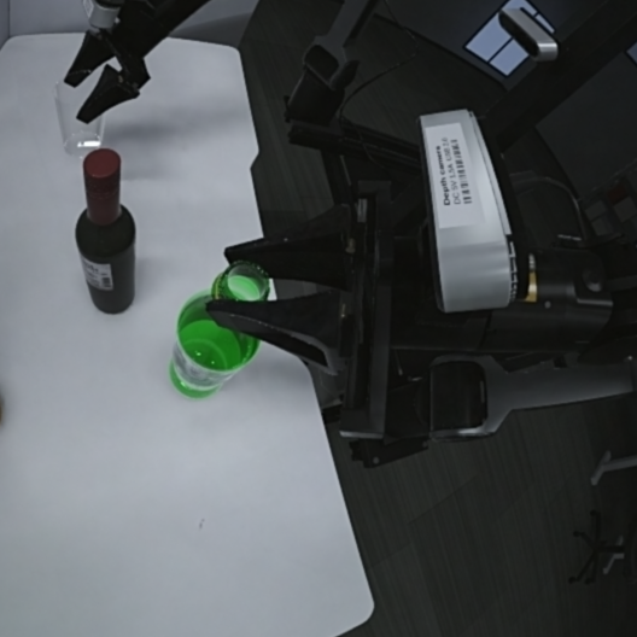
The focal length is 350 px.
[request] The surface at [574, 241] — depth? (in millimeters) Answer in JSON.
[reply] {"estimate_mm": 156}
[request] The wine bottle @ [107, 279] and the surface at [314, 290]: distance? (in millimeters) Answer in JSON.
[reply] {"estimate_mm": 848}
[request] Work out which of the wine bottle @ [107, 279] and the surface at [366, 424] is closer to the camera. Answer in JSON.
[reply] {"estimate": "surface at [366, 424]"}
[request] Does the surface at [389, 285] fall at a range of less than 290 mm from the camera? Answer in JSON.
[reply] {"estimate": true}
